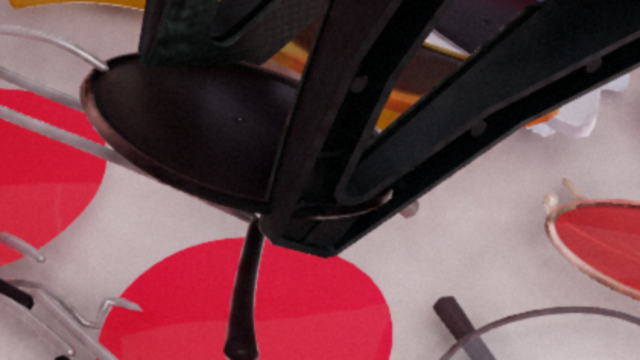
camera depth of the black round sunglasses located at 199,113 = 300 mm
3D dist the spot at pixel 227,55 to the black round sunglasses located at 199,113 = 18 mm
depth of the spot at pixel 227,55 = 315 mm
